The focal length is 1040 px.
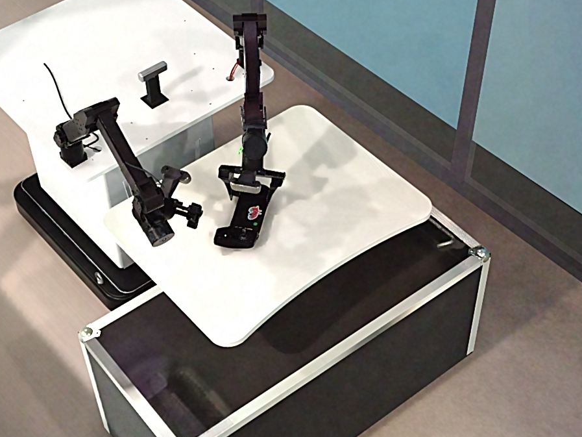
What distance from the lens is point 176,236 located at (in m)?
2.71

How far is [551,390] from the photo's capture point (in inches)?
126.31

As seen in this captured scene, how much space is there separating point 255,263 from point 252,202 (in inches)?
7.42

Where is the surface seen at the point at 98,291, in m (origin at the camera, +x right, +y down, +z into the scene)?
(-0.622, 0.235, 3.366)

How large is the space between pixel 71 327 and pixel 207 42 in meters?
1.02

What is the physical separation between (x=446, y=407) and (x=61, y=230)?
1.40 metres

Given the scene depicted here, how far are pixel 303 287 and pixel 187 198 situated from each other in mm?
434

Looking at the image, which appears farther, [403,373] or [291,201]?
[403,373]

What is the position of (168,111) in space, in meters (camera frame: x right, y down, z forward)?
(-0.346, -0.302, 2.942)

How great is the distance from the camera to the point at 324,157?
9.534 ft

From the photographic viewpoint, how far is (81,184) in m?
3.22

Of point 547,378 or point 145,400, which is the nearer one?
point 145,400

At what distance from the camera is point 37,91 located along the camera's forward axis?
300.5cm

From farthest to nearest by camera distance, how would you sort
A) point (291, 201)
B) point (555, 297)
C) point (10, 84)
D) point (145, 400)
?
point (555, 297) → point (10, 84) → point (291, 201) → point (145, 400)

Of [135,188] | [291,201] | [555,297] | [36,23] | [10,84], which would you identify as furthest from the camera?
[555,297]

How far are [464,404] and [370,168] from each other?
2.715 feet

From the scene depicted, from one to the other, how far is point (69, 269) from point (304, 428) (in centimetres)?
112.6

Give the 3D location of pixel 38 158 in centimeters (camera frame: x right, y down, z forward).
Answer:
(-83.1, -19.9, 343.7)

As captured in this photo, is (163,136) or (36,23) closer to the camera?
(163,136)

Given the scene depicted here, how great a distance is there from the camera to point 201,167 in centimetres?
288.3

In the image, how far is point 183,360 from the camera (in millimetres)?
2699

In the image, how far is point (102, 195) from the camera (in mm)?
3106

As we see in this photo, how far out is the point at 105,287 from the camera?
3.35 m
